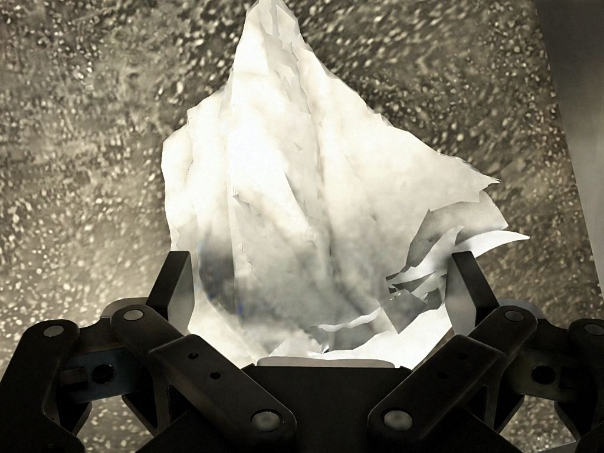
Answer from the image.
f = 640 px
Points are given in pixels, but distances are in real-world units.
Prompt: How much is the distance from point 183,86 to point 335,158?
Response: about 9.0 centimetres

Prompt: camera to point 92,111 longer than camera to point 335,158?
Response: yep

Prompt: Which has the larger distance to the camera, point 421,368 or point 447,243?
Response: point 447,243

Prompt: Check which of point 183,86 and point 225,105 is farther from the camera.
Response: point 183,86

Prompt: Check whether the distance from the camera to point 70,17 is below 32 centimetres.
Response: yep

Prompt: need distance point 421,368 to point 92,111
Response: about 18.2 centimetres

